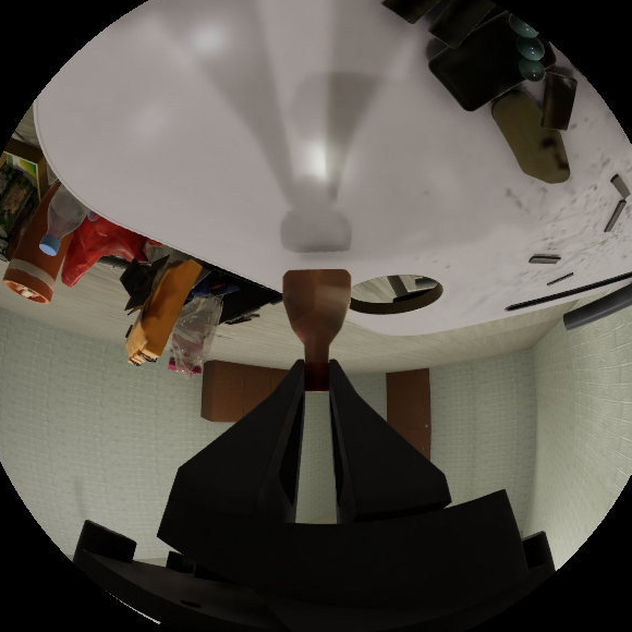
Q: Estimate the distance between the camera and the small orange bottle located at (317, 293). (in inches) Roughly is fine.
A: Approx. 4 inches.
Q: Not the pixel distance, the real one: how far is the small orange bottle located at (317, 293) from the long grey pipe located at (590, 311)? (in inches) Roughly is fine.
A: Approx. 14 inches.
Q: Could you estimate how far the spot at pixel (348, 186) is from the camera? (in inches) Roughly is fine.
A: Approx. 3 inches.
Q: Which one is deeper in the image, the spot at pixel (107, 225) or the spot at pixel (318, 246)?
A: The spot at pixel (107, 225).
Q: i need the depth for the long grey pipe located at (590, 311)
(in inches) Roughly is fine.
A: Approx. 7 inches.
